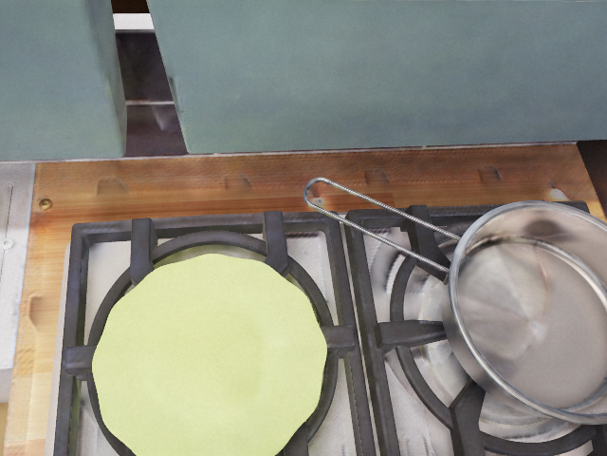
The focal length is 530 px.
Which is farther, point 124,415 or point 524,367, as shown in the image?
point 524,367

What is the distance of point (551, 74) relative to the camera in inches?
8.41

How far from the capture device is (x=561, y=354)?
248mm

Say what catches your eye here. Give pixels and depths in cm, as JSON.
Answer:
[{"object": "yellow green plate", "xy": [234, 385], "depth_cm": 22.5}]

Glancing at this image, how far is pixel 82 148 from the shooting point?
0.778ft

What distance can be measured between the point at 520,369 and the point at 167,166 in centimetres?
21.1

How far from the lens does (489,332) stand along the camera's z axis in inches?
9.80

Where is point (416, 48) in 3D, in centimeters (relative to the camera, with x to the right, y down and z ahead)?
(3.9, -6.2, 18.6)

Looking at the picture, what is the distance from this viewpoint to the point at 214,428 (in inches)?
8.43

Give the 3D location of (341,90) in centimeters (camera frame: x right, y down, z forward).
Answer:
(1.5, -5.4, 20.9)

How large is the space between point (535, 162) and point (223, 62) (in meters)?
0.233

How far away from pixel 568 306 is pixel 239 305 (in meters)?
0.157

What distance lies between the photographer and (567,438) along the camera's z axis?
0.240 metres

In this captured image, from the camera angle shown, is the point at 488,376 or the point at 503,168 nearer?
the point at 488,376

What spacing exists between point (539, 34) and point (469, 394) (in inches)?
5.87

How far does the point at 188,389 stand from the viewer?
0.222 m

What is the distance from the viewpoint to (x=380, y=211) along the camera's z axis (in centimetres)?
28.3

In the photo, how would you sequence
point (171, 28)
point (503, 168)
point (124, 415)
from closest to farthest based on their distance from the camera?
point (171, 28)
point (124, 415)
point (503, 168)
